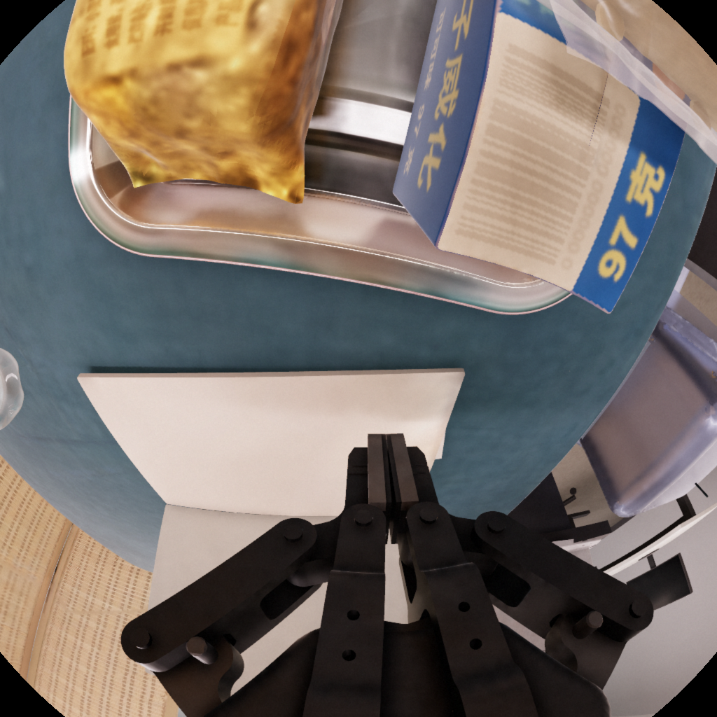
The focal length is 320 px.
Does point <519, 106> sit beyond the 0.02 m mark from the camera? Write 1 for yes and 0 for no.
1
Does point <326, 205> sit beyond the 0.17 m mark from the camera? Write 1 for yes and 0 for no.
0
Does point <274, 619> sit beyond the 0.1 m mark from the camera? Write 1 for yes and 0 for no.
0
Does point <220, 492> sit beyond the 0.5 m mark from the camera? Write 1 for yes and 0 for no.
0
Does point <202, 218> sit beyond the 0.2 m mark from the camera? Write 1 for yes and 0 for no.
0
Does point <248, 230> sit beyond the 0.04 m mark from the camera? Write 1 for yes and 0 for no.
1
